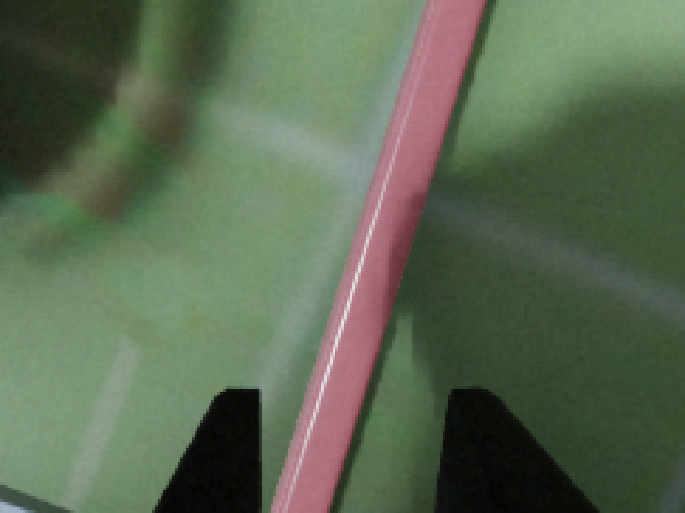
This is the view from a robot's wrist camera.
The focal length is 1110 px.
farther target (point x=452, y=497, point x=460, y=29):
Point x=460, y=29
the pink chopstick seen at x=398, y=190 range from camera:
12 cm
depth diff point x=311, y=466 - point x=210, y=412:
5 cm
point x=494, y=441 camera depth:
7 cm
